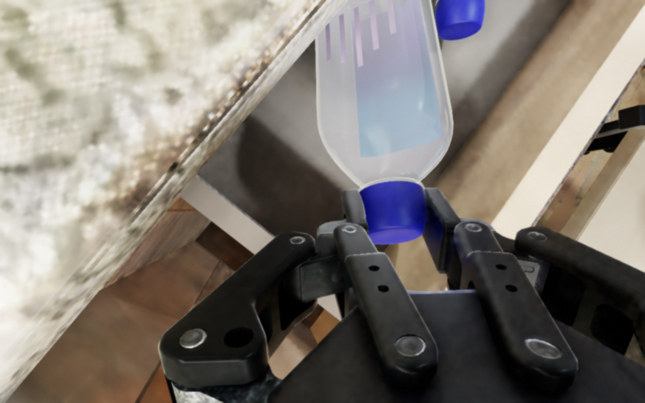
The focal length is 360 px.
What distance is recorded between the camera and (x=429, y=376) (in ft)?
0.225

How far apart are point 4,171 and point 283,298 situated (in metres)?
0.090

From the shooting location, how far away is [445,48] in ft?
0.886

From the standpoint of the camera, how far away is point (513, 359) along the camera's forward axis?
0.070 meters

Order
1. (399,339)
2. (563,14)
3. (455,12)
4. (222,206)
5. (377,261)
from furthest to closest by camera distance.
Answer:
(563,14), (455,12), (222,206), (377,261), (399,339)

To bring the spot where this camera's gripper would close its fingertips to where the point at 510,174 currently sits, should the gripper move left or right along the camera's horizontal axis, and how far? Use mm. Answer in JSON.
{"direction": "right", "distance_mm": 67}

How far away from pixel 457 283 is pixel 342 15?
0.135 m

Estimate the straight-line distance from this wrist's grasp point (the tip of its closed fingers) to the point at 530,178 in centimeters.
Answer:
7.3

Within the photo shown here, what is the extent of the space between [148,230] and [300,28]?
0.289 ft

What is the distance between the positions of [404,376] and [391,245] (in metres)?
0.192

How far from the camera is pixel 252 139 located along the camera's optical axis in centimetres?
24.1

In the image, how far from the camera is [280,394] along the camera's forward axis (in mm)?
71

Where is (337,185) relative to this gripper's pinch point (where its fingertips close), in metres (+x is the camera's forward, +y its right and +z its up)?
(0.080, -0.021, 0.015)

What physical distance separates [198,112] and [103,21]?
0.119 feet

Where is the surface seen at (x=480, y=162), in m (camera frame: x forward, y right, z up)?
(0.228, 0.100, 0.025)

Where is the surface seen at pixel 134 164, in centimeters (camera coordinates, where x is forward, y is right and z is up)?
(10.5, -5.5, 1.1)

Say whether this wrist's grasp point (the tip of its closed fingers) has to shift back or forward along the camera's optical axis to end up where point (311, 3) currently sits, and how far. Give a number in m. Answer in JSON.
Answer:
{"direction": "back", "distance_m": 0.053}

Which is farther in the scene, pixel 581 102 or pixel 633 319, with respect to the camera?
pixel 581 102

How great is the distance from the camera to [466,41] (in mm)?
274

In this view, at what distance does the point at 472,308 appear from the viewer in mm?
90

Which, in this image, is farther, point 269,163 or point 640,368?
point 269,163

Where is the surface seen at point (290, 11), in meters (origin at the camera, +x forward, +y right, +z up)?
(0.116, -0.010, 0.061)

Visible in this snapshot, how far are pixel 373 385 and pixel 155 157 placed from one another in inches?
3.34

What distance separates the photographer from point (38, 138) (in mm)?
100

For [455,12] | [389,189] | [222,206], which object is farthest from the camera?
[455,12]

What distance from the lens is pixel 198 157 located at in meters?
0.118

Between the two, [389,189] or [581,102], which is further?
[581,102]
